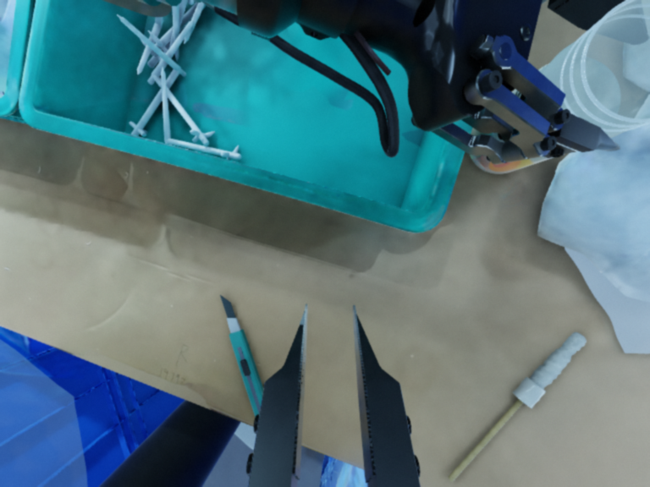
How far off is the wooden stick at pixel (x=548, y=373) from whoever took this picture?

Roughly 23 centimeters.

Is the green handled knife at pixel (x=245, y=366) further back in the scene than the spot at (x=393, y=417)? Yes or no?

Yes.

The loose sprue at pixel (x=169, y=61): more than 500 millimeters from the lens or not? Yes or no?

No.

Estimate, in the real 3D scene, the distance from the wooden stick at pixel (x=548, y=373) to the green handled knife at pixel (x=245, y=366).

Roughly 29 centimeters.

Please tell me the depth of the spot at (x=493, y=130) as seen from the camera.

Roughly 13 centimeters.

